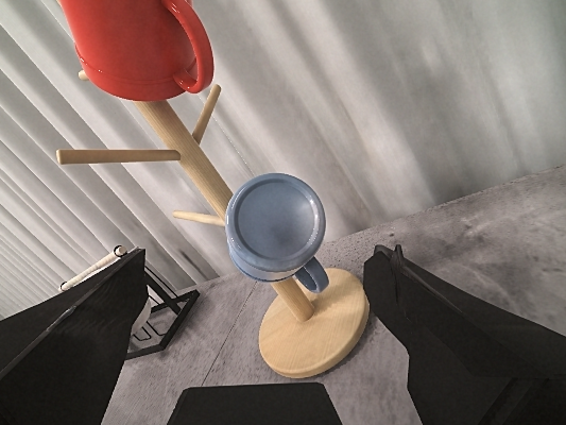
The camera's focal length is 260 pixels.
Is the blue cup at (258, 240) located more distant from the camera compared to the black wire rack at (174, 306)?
no

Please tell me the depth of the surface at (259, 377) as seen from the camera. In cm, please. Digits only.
27

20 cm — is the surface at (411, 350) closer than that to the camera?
yes

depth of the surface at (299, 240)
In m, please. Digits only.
0.16

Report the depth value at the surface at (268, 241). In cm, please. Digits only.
16

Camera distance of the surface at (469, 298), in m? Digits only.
0.08

